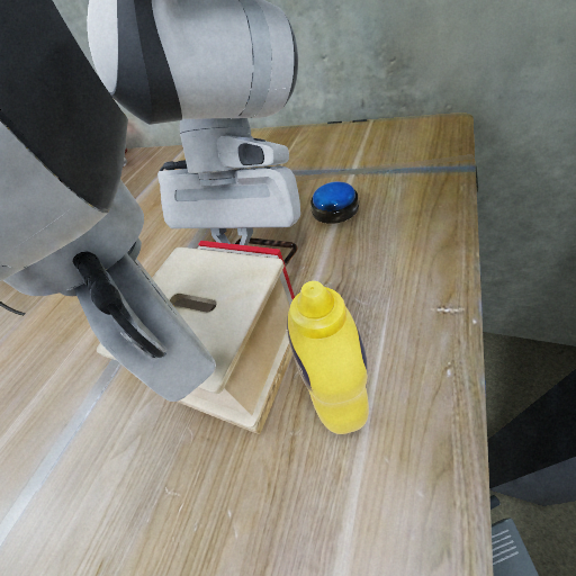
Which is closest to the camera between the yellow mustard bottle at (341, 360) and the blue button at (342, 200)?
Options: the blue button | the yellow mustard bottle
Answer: the yellow mustard bottle
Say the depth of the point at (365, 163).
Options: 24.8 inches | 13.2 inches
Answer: 24.8 inches
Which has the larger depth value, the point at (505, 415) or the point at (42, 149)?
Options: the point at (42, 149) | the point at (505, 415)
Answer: the point at (505, 415)
